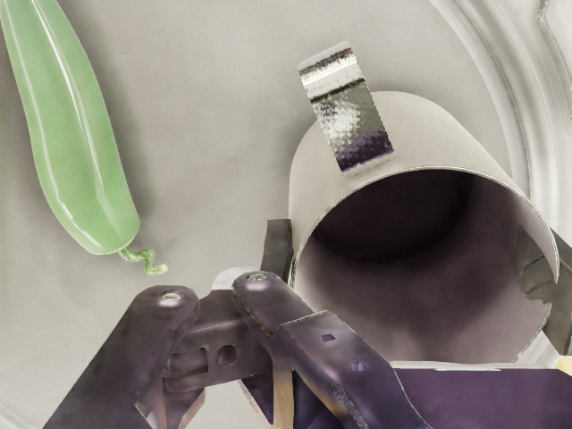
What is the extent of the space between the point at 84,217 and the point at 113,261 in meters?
0.044

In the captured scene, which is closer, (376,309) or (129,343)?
(129,343)

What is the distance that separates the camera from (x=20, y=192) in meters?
0.228

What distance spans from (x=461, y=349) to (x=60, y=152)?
0.153 metres

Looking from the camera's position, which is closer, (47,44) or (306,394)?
(306,394)

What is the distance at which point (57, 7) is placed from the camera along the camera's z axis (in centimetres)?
18.4

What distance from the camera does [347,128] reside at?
4.86 inches

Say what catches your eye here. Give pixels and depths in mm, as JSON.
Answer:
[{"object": "small green chilli pepper", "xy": [96, 186], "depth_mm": 197}]

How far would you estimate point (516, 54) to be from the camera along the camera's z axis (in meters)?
0.192

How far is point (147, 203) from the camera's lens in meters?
0.228

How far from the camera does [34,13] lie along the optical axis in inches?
6.97

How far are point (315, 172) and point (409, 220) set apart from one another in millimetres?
78

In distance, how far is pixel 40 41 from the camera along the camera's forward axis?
0.591 feet

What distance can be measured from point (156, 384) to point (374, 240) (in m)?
0.143

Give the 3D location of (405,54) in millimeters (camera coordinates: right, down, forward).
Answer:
(45, -60, 199)

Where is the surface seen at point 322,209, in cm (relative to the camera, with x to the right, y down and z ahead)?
(0.9, -0.1, 13.0)

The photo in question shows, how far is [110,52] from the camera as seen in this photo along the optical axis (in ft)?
0.666

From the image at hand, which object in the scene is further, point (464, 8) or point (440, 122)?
point (464, 8)
